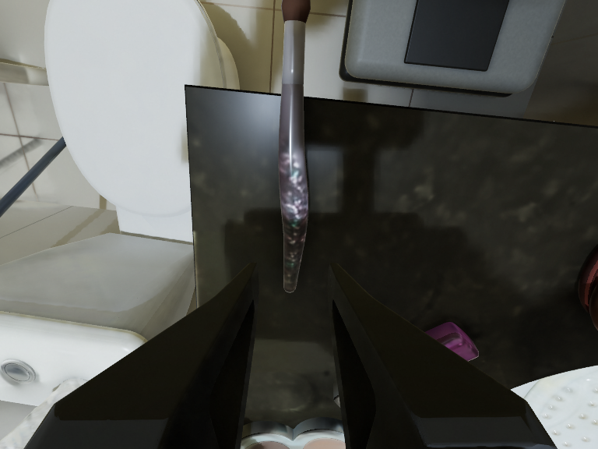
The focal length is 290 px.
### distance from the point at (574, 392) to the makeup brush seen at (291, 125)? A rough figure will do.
12 inches

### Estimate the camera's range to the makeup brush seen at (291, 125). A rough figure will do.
4 inches

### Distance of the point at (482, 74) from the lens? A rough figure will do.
28 inches

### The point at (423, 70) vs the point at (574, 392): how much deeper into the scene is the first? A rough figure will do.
19 inches

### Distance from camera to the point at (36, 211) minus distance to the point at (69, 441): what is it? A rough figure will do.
40 inches

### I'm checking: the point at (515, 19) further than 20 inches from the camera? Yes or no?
yes

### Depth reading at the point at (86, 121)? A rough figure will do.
23 inches

